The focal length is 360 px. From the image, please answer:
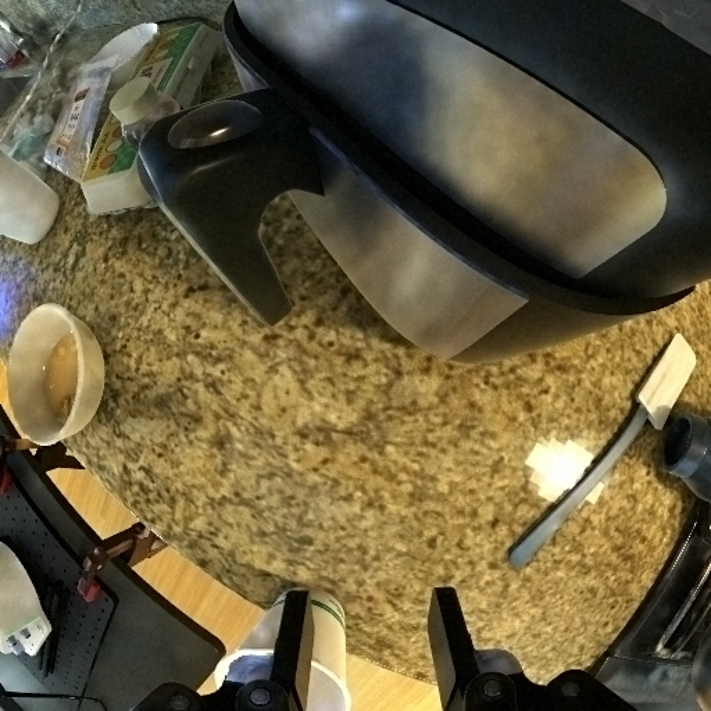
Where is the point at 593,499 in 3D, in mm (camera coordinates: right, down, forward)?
(212, 128, 253)

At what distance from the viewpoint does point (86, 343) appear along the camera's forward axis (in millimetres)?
249

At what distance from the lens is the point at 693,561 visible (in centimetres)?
22.7

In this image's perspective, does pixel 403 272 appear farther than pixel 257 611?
No

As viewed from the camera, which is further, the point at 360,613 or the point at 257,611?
the point at 257,611

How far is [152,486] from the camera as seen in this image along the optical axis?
0.281m

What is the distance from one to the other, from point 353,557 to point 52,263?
0.471 meters

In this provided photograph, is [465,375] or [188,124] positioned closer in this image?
[188,124]

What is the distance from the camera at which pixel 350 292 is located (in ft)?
0.951

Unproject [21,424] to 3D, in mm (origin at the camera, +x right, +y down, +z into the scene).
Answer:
(-321, 66, 235)

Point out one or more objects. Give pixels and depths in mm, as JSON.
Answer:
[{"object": "plastic food bag", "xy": [78, 136], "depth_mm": 301}, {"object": "spatula", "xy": [668, 381], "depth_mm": 251}, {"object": "white bowl", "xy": [38, 365], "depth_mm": 276}]

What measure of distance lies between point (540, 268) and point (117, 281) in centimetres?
37.4

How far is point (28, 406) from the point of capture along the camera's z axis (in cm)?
25.5

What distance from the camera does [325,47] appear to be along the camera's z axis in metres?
0.071

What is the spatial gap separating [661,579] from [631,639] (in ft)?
0.259

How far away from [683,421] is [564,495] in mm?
142

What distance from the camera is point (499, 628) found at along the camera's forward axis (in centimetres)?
24.4

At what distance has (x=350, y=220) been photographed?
0.422 ft
